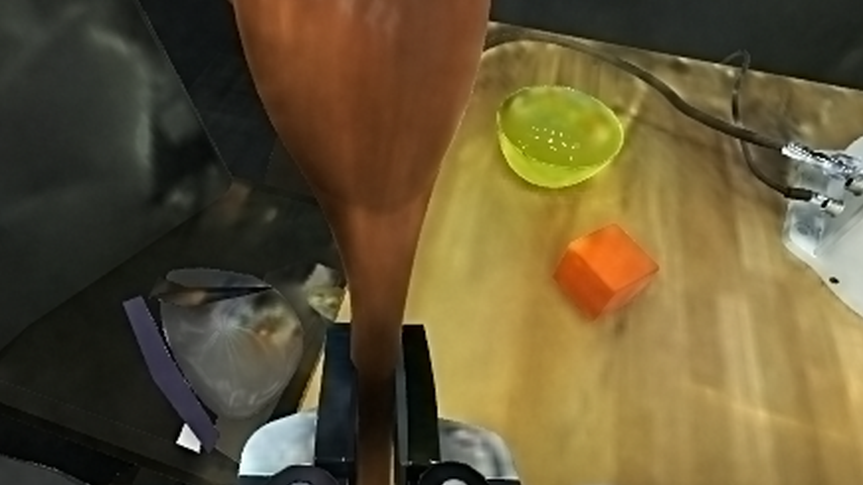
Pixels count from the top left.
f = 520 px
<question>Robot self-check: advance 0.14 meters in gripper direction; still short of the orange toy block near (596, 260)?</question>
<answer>Yes</answer>
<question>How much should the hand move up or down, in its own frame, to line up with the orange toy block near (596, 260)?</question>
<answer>0.126 meters down</answer>
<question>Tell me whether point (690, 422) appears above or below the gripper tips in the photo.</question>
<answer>Below</answer>
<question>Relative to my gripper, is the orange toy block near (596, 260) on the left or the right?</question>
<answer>Right</answer>
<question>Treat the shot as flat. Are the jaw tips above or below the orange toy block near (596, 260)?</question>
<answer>Below</answer>
